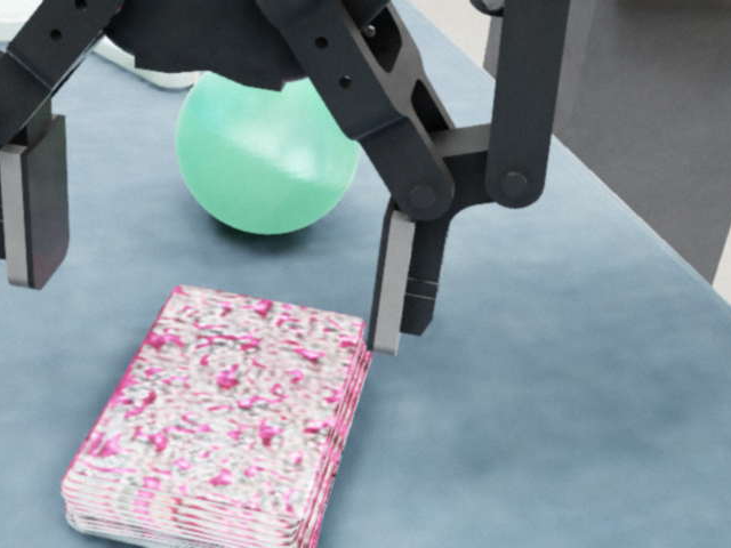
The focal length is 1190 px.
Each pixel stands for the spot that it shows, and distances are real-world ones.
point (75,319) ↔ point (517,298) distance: 14.5 cm
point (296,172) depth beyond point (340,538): 8.4 cm
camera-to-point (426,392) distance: 35.3 cm
